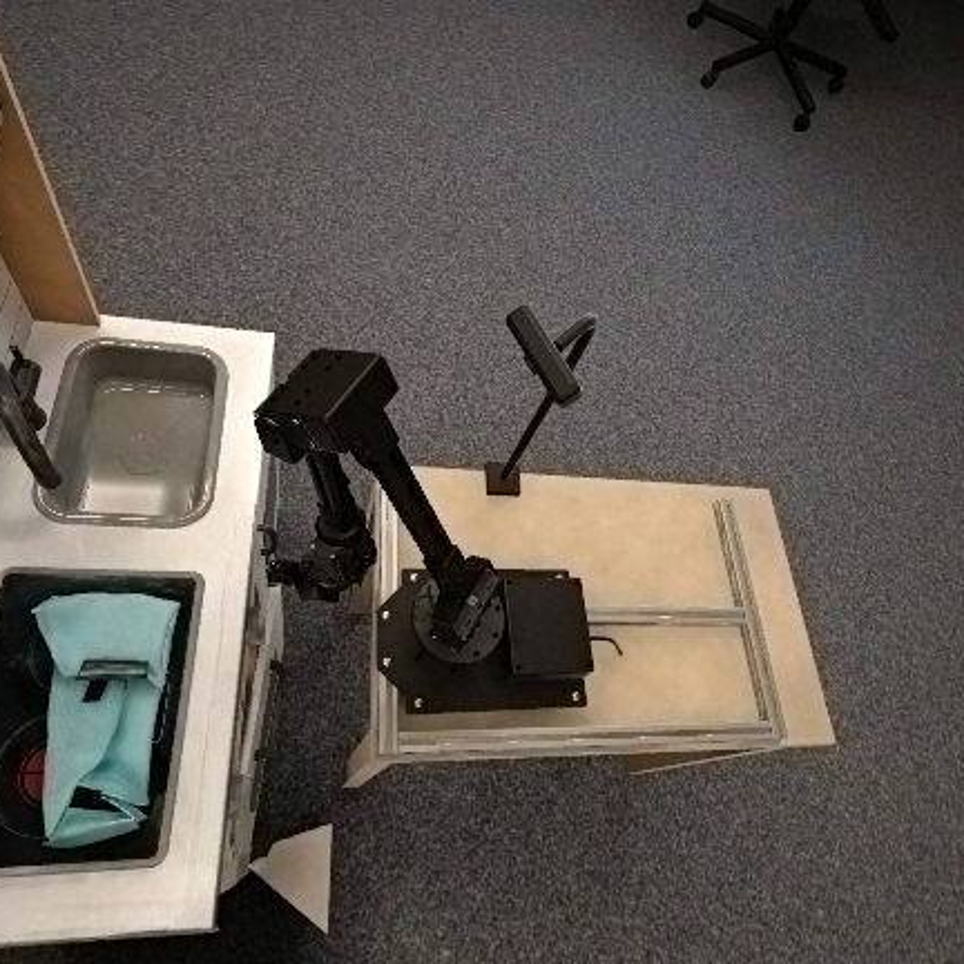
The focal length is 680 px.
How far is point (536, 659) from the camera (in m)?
0.71
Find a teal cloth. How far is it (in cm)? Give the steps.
Pixel: (101, 634)
Edge pixels: (105, 593), (116, 834)
Apparent span = √((116 − 105)² + (834 − 593)²) = 241 px
True span ≈ 21.8 cm
Distance from the camera = focal length × true span ÷ apparent span = 680 × 21.8 ÷ 241 = 61.5 cm
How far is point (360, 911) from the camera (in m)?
1.09
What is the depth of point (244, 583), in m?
0.75
